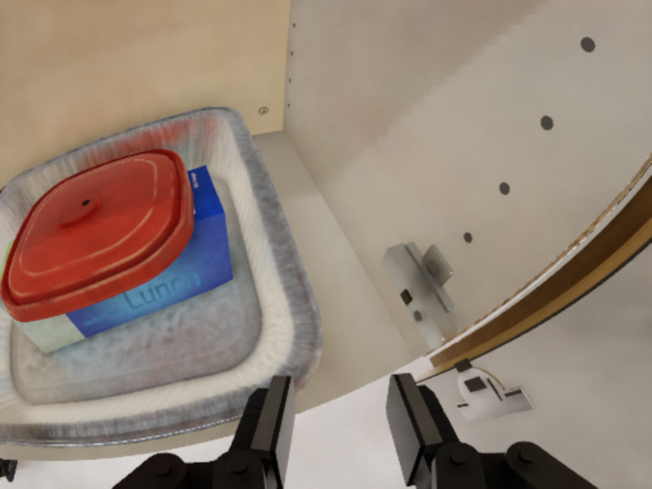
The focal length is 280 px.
Question: How much distance lies between the spot at column 63, row 213 and the red lid at column 69, row 242, point to point? Answer in a sentence.
Answer: The direct distance between the spot at column 63, row 213 and the red lid at column 69, row 242 works out to 0.033 m.

Question: How much distance lies between the spot at column 124, row 33 and the spot at column 350, row 306, point to point? Answer in a sentence.
Answer: The direct distance between the spot at column 124, row 33 and the spot at column 350, row 306 works out to 0.321 m.

Question: How much distance lies between the spot at column 325, row 285 and the spot at column 347, row 106, point to point? Answer in a sentence.
Answer: The direct distance between the spot at column 325, row 285 and the spot at column 347, row 106 works out to 0.136 m.

Question: How much distance lies between the spot at column 116, row 101 and the spot at column 105, row 368, point to point? Answer in a sentence.
Answer: The direct distance between the spot at column 116, row 101 and the spot at column 105, row 368 works out to 0.253 m.

Question: what is distance of the spot at column 116, row 101 to the camera
Answer in a sentence.
Answer: The distance from the camera to the spot at column 116, row 101 is 0.209 m.

Question: Camera-to-red lid at column 69, row 242 range? Answer in a sentence.
Answer: The red lid at column 69, row 242 lies at roughly 0.122 m from the camera.

Question: Let me know the depth of the spot at column 124, row 33. Answer in a sentence.
Answer: The spot at column 124, row 33 appears at a camera distance of 0.161 m.

Question: Please compare the spot at column 325, row 285 and the spot at column 347, row 106 and say which is nearer to the camera. Answer in a sentence.
Answer: The nearer to the camera, of the spot at column 325, row 285 and the spot at column 347, row 106, is the spot at column 347, row 106.

